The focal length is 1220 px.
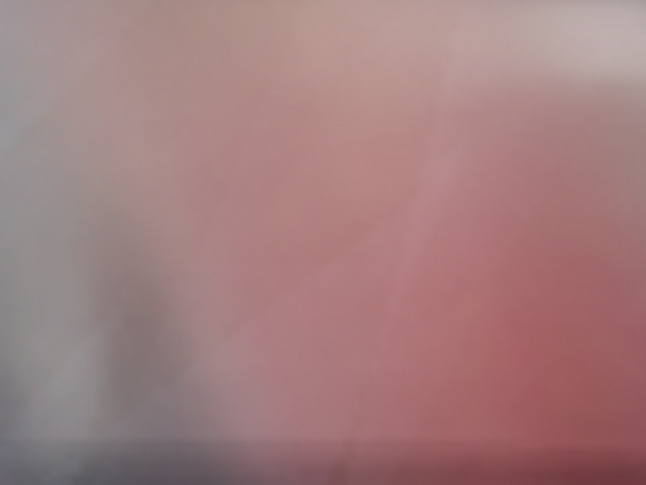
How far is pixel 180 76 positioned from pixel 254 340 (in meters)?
0.014

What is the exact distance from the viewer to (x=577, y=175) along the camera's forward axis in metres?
0.061

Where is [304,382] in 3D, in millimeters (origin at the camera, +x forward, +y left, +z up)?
(62, 1, -7)

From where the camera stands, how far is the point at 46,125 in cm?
6.0

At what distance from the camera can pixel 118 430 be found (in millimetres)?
62

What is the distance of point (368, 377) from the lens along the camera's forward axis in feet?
0.204

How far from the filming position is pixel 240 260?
0.201 ft

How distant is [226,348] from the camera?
0.062m

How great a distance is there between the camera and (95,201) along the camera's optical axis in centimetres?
6.1

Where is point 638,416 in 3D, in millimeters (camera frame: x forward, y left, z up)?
(63, -16, -9)

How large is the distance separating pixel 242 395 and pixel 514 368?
0.045ft

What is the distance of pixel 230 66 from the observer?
0.060 metres

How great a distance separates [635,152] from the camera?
0.201ft

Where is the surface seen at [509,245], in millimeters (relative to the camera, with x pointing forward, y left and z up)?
(61, -9, 0)
